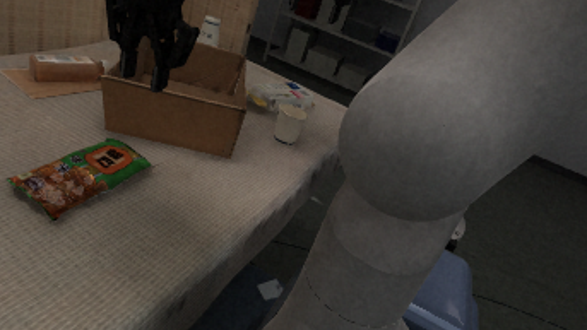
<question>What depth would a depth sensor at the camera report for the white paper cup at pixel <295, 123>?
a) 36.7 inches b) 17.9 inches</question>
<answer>a)</answer>
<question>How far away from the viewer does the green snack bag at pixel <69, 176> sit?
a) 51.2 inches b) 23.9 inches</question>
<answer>b)</answer>
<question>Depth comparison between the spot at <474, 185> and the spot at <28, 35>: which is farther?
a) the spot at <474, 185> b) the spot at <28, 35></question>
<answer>b)</answer>
